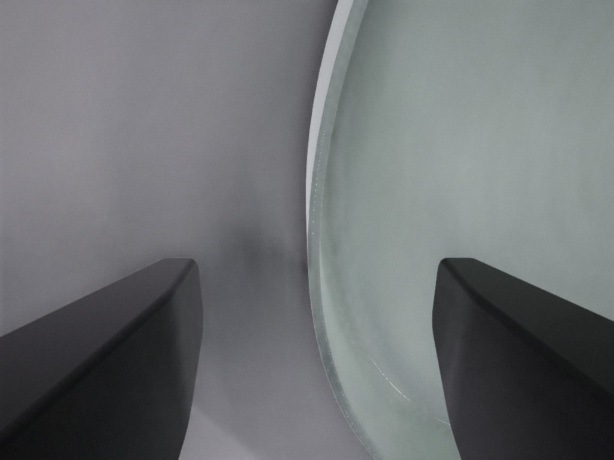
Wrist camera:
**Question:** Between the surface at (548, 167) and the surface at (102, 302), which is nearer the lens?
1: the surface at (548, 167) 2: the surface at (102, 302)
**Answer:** 2

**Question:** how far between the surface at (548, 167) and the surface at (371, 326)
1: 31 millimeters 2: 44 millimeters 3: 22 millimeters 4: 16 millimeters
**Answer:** 2

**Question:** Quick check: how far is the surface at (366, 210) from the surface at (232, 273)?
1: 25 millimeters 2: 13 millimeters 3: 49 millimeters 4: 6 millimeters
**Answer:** 1

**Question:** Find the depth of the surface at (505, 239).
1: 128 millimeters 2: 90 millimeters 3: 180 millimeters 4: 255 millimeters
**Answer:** 1

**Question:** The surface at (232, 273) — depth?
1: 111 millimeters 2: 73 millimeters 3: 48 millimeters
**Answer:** 1

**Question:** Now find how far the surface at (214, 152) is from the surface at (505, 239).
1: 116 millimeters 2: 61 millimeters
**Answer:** 2

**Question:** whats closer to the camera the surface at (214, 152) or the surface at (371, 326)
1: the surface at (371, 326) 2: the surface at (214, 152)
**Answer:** 2

